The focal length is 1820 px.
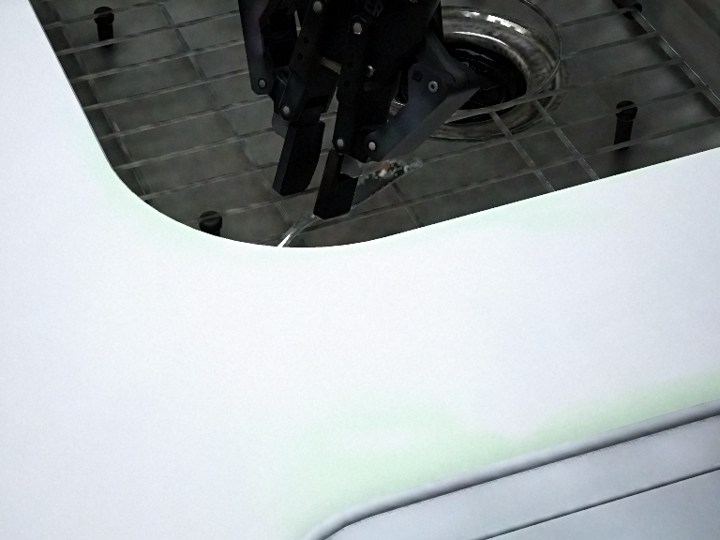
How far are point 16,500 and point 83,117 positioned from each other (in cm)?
16.9

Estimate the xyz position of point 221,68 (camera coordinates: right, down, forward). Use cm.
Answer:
(-8.0, -11.6, 104.8)

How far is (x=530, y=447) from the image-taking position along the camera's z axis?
51.3 centimetres

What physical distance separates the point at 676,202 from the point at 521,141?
418mm

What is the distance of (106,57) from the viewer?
41.28 inches

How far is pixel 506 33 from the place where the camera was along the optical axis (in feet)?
3.56

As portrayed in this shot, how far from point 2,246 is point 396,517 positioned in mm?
166

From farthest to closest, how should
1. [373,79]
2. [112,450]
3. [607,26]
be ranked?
[607,26], [373,79], [112,450]

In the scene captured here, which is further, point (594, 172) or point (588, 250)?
point (594, 172)

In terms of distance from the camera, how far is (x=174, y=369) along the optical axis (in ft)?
1.75

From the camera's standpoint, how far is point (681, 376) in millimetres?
534

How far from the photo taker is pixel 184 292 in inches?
21.97

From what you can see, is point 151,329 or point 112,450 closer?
point 112,450

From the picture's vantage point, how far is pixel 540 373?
535 mm

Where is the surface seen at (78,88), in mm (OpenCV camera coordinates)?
(-159, -102, 1025)

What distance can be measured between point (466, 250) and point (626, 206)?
2.26 inches

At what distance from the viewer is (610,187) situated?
0.60 m
